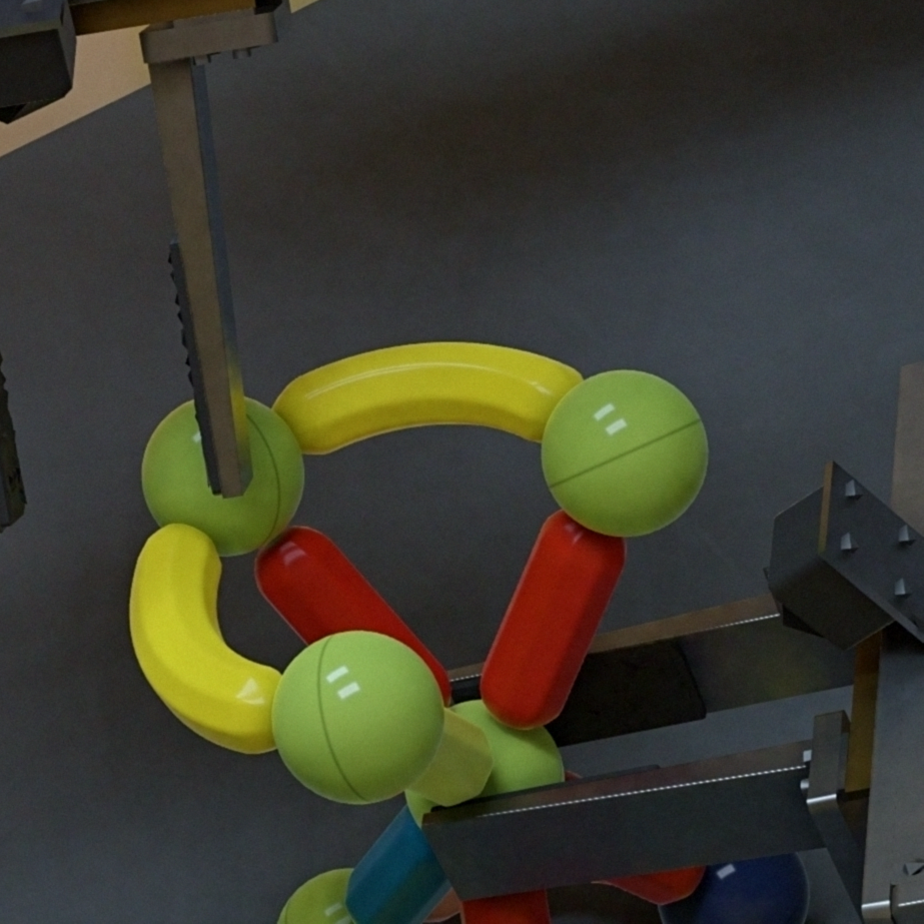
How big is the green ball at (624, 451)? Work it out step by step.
Physical size ≈ 3.4 cm
Edges: (624, 370), (624, 536)
Size in the image = 536 - 370 = 166 px
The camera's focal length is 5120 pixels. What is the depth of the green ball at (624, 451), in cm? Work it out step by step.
Depth = focal length · physical size / size in the image = 5120 · 3.4 / 166 = 104.9 cm
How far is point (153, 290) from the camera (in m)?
1.392
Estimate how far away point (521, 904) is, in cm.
108.7
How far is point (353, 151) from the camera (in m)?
1.421
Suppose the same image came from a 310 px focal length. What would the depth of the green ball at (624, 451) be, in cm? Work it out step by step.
Depth = focal length · physical size / size in the image = 310 · 3.4 / 166 = 6.3 cm
